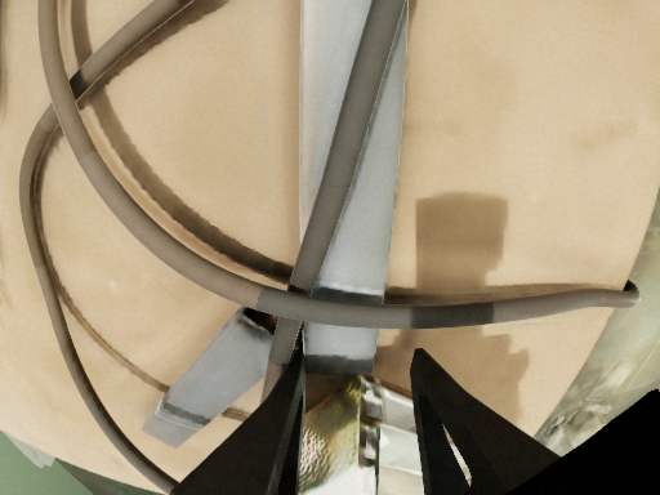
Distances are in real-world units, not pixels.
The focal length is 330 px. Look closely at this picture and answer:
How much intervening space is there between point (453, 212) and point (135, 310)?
0.13 meters

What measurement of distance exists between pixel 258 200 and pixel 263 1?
0.192 feet

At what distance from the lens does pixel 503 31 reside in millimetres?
74

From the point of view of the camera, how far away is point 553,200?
0.10 meters

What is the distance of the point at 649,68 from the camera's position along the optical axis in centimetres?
7.1

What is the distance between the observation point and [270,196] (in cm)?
9.9

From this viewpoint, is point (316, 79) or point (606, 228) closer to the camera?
point (316, 79)

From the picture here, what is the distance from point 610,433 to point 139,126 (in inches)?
4.54

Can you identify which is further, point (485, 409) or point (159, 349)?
point (159, 349)

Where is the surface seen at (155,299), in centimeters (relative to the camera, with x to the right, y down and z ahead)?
(-6.8, 2.0, 11.7)

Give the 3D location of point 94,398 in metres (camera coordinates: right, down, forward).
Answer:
(-0.099, 0.064, 0.106)

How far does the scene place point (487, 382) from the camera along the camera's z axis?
5.52 inches

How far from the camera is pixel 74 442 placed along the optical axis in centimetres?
19.5

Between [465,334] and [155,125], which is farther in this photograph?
[465,334]

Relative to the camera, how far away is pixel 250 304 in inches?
3.35

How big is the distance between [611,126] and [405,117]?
8.0cm

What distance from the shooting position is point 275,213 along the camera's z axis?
10.1cm
